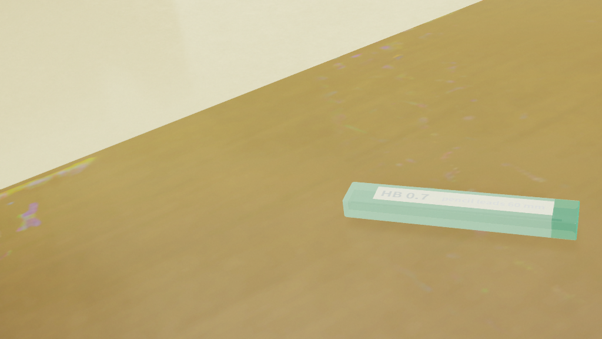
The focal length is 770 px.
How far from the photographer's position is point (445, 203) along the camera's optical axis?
0.217 m

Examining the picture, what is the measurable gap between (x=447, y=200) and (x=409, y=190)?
0.48 inches

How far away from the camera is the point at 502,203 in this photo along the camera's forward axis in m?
0.214

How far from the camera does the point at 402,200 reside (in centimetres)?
22.1

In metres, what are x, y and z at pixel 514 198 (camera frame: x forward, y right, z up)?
(0.215, 0.060, -0.008)

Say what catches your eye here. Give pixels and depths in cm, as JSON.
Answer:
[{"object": "clear green lead case", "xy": [387, 203], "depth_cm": 22.1}]

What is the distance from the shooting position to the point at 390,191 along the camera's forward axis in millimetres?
226

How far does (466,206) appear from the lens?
215 millimetres

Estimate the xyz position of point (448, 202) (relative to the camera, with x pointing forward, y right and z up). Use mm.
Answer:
(218, 42, -9)

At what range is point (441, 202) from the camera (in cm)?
21.8

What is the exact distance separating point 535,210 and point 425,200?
0.030 meters

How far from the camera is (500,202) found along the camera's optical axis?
8.44 inches

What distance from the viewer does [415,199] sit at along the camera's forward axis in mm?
221

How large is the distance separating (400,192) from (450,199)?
1.5 centimetres
